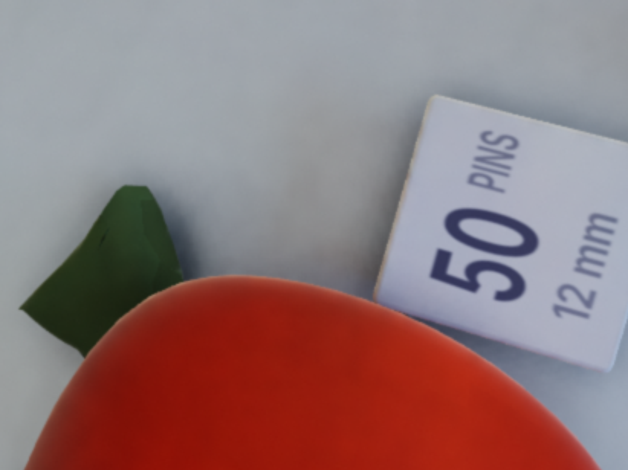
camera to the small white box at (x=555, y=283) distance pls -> 2.4 in.
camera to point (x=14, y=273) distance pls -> 5.5 in.
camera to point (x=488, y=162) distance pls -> 2.7 in.
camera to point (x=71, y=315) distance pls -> 4.2 in.
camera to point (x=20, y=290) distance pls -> 5.5 in.
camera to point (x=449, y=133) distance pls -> 2.8 in.
